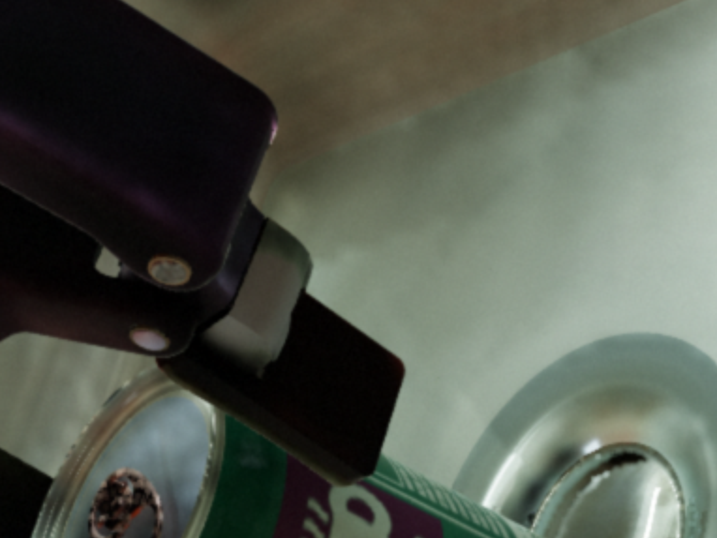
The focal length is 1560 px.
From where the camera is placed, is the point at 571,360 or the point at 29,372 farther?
the point at 29,372

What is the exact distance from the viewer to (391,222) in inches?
17.32

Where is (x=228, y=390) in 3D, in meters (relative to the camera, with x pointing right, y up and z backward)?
(-0.018, -0.017, -0.220)

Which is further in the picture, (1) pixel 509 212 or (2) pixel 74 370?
(2) pixel 74 370

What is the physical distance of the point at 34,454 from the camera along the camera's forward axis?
47.9 centimetres

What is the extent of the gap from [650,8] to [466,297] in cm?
8.7

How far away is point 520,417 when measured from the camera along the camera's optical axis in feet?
1.182

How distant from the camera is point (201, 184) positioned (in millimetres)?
193

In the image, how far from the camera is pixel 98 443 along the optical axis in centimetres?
28.3

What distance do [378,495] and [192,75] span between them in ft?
0.307

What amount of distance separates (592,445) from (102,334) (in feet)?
0.530

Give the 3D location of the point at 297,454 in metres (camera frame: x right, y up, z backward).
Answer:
(-0.009, -0.027, -0.228)

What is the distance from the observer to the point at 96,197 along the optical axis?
0.187 metres

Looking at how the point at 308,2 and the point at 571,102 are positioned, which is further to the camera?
the point at 308,2

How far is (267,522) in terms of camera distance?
9.66 inches

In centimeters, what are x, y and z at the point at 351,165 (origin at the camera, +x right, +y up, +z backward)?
(-0.2, 3.1, -47.2)

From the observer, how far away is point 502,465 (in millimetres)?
359

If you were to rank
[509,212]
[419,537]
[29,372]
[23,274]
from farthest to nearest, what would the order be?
[29,372]
[509,212]
[419,537]
[23,274]

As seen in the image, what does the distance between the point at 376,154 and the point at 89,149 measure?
281 mm

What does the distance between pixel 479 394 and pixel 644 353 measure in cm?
5.1

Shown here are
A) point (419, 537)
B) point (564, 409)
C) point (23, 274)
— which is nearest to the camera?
point (23, 274)

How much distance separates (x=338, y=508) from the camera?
0.256 m

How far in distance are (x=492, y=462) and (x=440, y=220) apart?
8.4cm
